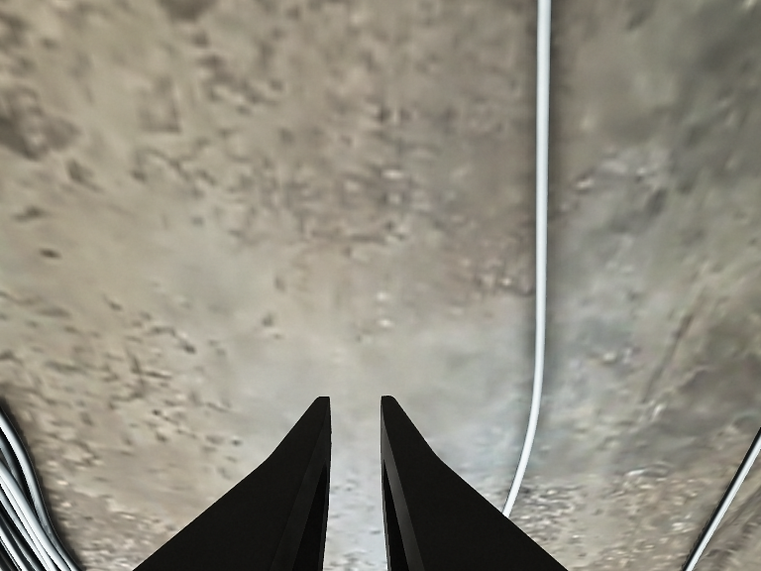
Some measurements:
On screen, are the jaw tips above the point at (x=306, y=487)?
Yes.
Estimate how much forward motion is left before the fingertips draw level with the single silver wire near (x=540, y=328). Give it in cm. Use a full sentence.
In the gripper's forward direction, the gap from the tips to the single silver wire near (x=540, y=328) measures 4.2 centimeters.
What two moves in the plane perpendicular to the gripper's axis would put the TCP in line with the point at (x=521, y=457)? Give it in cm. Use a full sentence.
Aligning the claw with the point at (x=521, y=457) in the gripper frame takes 6.8 centimeters right and 6.9 centimeters down.
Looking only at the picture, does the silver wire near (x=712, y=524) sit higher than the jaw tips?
No.
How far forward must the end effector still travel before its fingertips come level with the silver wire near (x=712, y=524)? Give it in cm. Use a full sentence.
The silver wire near (x=712, y=524) lies ahead of the gripper tips, along the gripper axis, by 5.0 centimeters.
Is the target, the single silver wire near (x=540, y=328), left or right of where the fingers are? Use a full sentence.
The single silver wire near (x=540, y=328) lies to the gripper's right.
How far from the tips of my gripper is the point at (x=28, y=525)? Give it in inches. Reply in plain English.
Straight-line range from the fingertips to the point at (x=28, y=525): 7.6 inches.
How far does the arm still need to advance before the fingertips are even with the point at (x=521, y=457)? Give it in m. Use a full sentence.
Along the gripper's pointing direction, the point at (x=521, y=457) lies ahead of the fingertips by 0.048 meters.
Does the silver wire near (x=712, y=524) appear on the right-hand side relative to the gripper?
Yes.
